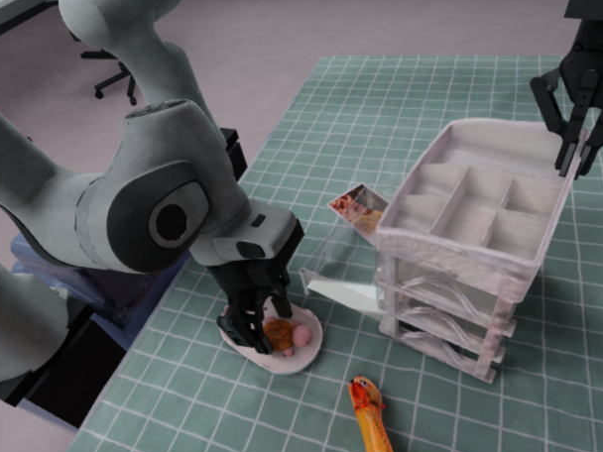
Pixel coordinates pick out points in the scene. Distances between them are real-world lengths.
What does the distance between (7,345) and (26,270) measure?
12.89 inches

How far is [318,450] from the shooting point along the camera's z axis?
1.612 ft

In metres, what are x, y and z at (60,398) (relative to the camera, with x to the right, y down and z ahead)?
(-0.385, 0.277, 0.657)

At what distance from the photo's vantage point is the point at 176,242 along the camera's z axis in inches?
14.37

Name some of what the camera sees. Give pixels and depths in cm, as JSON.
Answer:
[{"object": "orange rubber chicken", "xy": [368, 419], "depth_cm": 45.9}, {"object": "white drawers", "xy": [475, 206], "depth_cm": 46.2}]

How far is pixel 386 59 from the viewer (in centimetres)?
112.4

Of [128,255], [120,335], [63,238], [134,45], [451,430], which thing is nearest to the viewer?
[128,255]

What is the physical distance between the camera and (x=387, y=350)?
1.843ft

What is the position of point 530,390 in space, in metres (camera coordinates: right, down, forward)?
(0.278, 0.200, 0.497)

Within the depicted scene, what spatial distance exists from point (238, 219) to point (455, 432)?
0.354m

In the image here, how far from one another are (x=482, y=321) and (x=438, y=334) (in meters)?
0.075

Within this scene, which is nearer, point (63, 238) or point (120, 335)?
point (63, 238)

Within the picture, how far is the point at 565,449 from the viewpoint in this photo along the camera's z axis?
449 mm

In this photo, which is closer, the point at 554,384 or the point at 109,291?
the point at 554,384

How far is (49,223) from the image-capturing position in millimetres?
381

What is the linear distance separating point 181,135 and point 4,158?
151mm

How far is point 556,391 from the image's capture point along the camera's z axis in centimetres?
49.1

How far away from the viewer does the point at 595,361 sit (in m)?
0.507
